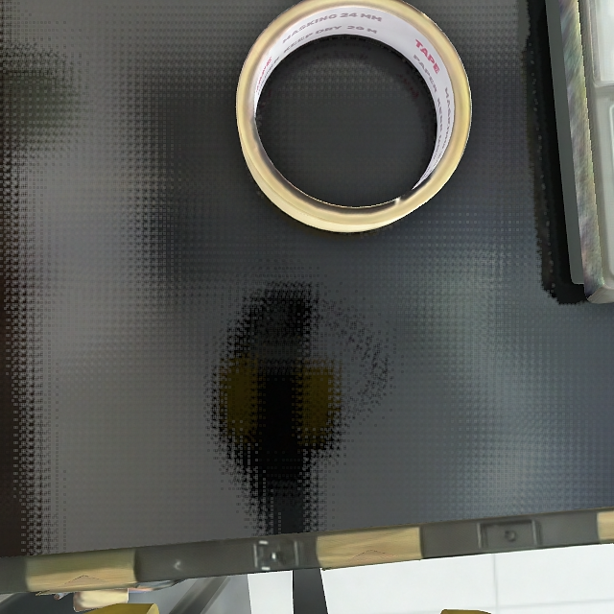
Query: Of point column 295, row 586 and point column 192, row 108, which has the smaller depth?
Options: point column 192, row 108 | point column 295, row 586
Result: point column 192, row 108
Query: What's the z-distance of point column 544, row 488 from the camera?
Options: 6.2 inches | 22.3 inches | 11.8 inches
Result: 11.8 inches
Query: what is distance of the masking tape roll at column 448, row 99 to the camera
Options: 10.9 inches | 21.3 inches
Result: 10.9 inches
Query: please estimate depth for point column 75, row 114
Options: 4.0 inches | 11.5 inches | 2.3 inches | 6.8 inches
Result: 11.5 inches
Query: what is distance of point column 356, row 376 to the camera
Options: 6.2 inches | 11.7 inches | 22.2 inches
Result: 11.7 inches
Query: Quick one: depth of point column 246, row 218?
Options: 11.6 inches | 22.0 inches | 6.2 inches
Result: 11.6 inches
